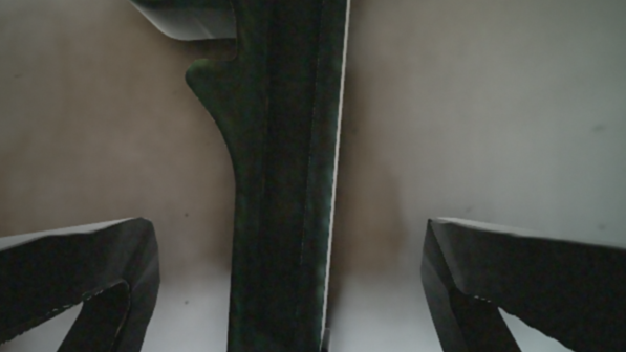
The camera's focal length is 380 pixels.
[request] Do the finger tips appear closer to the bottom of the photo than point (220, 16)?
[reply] Yes.
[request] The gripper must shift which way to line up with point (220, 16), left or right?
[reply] It's left for point (220, 16).
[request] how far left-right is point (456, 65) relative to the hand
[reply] Approximately 1.7 in to the right.
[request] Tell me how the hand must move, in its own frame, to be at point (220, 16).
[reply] It's 0.7 in to the left, 1.8 in up and 1.3 in forward.
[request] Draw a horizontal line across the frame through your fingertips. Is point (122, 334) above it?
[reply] No.
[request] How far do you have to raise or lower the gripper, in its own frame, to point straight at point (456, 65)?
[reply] That's 1.4 in up, gripper frame.
